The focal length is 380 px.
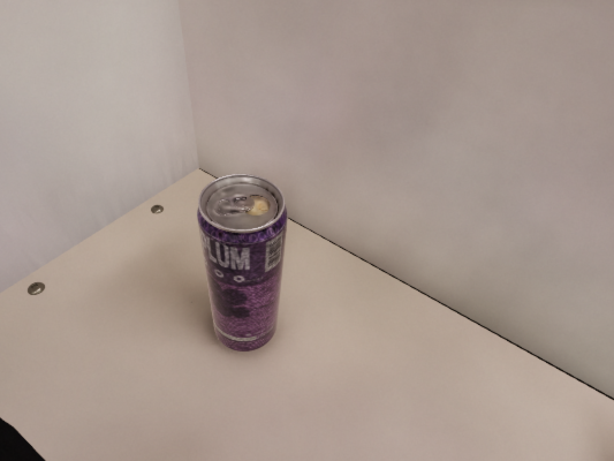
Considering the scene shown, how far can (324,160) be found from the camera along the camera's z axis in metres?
0.375

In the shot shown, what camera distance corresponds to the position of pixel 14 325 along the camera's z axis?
332 millimetres

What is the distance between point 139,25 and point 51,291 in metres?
0.256

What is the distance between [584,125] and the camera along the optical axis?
0.234 meters

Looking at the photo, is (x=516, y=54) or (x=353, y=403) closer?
(x=516, y=54)

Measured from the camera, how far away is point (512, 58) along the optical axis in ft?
0.776

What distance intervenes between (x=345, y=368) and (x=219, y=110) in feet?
0.977

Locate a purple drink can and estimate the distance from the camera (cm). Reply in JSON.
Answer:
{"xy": [245, 231], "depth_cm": 22.3}

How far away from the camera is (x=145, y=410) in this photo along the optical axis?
0.969 ft

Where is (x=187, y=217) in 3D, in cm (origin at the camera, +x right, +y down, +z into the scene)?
(-13.8, -1.5, 44.1)

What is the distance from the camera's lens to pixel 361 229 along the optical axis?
0.400 m

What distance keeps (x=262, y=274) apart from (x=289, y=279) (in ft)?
0.460

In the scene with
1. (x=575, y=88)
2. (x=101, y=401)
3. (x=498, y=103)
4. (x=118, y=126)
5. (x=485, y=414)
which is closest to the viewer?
(x=575, y=88)

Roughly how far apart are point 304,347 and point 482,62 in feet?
0.870

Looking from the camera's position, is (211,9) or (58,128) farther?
(211,9)

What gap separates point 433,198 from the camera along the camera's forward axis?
0.328 meters

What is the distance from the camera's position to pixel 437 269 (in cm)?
37.1

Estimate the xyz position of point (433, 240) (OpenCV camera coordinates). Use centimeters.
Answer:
(11.9, 0.9, 35.4)
